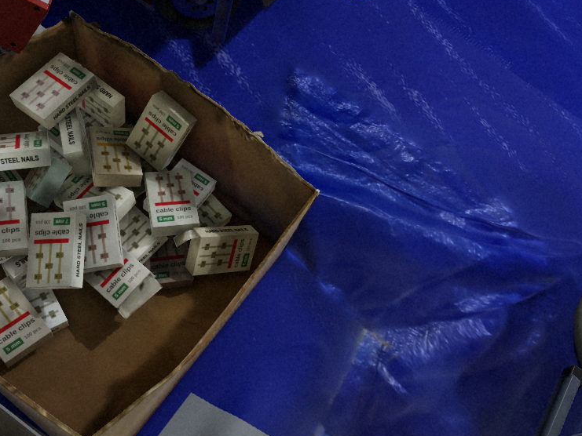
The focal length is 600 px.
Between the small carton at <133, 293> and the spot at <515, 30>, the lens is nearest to the small carton at <133, 293>.
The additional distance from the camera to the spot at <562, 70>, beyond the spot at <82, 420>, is 517 mm.
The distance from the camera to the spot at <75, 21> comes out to 798 mm.
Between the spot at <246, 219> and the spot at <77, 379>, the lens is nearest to the spot at <77, 379>.
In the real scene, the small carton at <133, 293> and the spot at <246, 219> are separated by 222 mm, point to point.
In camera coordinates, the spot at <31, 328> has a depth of 730 mm.
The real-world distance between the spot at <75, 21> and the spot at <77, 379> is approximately 469 mm.
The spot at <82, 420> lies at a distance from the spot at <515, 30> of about 1123 mm.
